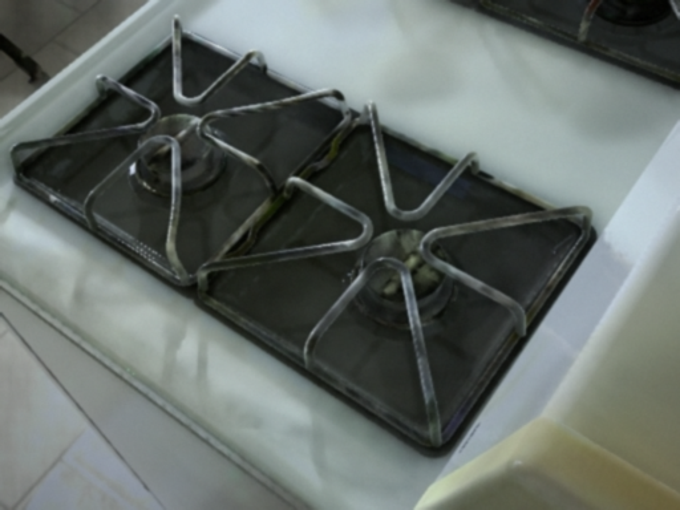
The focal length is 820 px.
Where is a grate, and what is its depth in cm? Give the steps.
Position in the image: (586, 227)
Endpoints: (286, 182), (522, 337)
Apparent size = √((522 - 286)² + (337 - 182)²) = 282 px
Actual size ≈ 21.7 cm
Distance from the camera = focal length × actual size / apparent size = 820 × 21.7 / 282 = 63.1 cm
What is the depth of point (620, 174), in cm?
65.4
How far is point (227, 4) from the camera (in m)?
0.820
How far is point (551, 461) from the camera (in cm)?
24.5
